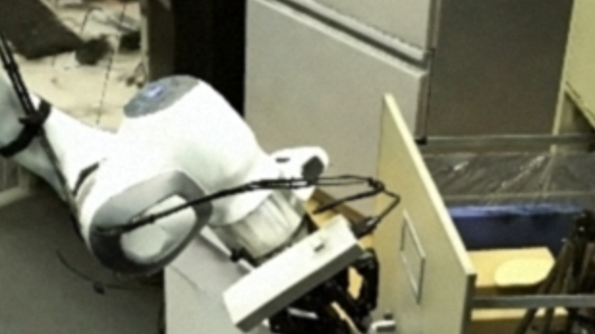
Does the small black tripod @ (586,226) lie farther from the camera than the spot at pixel (339,76)?
A: Yes B: No
B
How much distance separates the camera from the spot at pixel (509,114)?
A: 179 cm B: 349 cm
A
Tell me how far it is between the spot at pixel (464,64) and the small black tripod @ (586,226).
A: 115 cm B: 37 cm C: 79 cm D: 54 cm
D
From where this photo was taken, how far away is the spot at pixel (408,184)?
A: 116 cm B: 203 cm
A
Say the depth of the spot at pixel (279,159).
A: 212 cm B: 394 cm C: 730 cm D: 114 cm
D
How far away does the spot at pixel (395,76) sit from the point where this was shot?
A: 164 cm B: 369 cm C: 554 cm D: 246 cm
A
How much distance separates the camera from the spot at pixel (464,64)?
A: 31 cm B: 55 cm C: 166 cm D: 95 cm
C
what depth is the spot at pixel (111,161) at
A: 456 cm B: 104 cm C: 218 cm D: 955 cm
B
